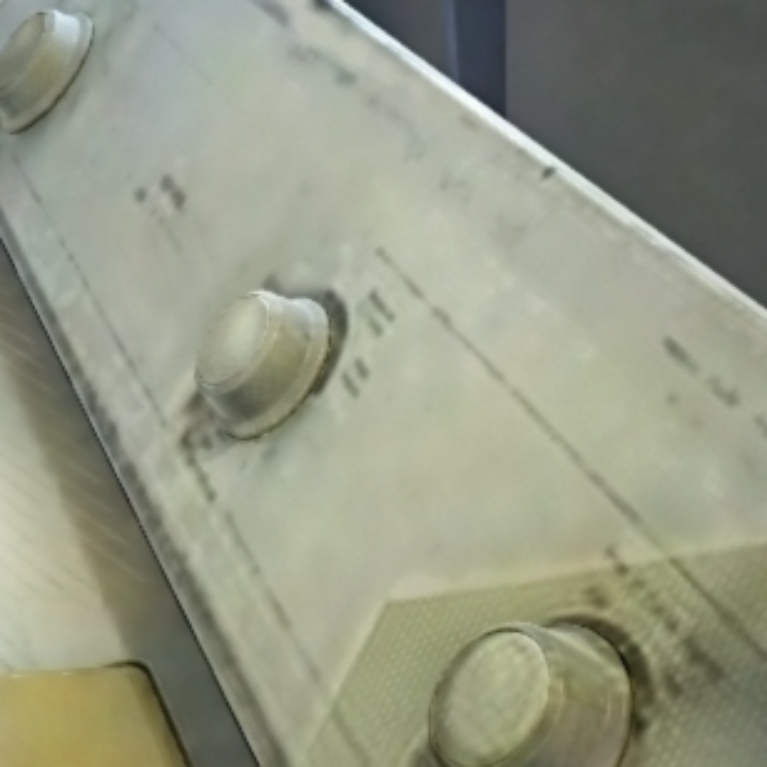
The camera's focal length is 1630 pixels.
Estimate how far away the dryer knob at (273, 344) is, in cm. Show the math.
True size ≈ 4.6 cm
Edges: (213, 405), (316, 302)
Size in the image = √((316 - 213)² + (405 - 302)²) = 146 px
Distance from the camera = focal length × true size / size in the image = 1630 × 4.6 / 146 = 51.4 cm
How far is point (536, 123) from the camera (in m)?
1.128
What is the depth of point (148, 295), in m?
0.600
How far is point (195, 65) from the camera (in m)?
0.666
